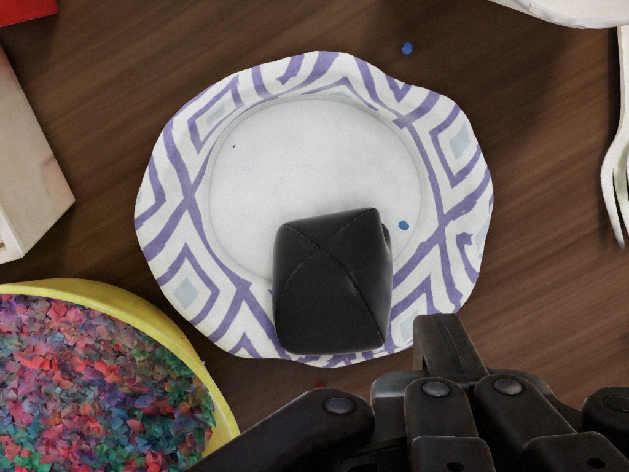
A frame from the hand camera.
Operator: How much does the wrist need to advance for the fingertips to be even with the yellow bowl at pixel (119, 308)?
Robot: 8.8 centimetres or so.
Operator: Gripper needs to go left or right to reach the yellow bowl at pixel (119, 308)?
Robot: That's left.
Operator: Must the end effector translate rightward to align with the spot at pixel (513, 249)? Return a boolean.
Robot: true
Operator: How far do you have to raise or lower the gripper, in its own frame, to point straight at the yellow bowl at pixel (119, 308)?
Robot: Move 2.4 centimetres down.
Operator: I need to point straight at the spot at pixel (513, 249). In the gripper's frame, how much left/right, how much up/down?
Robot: Shift 6.7 centimetres right and 1.8 centimetres down.
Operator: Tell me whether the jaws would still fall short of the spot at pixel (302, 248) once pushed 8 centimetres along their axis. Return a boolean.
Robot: true
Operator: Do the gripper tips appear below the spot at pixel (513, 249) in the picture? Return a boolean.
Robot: True.
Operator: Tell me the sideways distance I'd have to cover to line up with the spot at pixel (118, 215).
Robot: 12.1 centimetres left, more or less.
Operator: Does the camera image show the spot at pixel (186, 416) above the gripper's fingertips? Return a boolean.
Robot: False.
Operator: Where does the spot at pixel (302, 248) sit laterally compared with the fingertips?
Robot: Estimate: 3.4 centimetres left.
